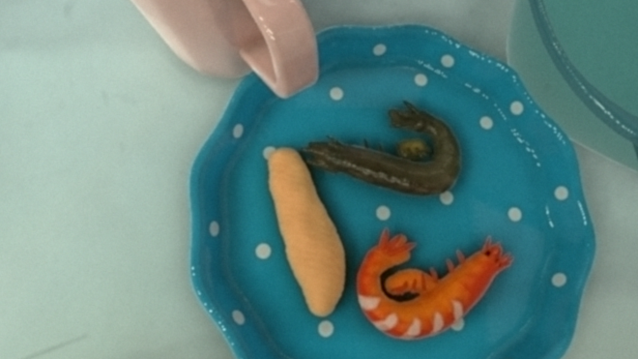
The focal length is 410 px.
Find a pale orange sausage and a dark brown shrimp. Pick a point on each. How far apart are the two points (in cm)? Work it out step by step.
Pale orange sausage: pixel (320, 251), depth ≈ 19.0 cm
Dark brown shrimp: pixel (362, 160), depth ≈ 20.2 cm
Offset across the image ≈ 4.7 cm
Depth offset = 20.2 − 19.0 = 1.2 cm
Total distance = √(offset across the image² + depth offset²) = √(4.7² + 1.2²) = 4.9 cm
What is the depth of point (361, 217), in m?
0.21
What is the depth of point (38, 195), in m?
0.20
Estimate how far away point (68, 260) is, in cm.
19.7
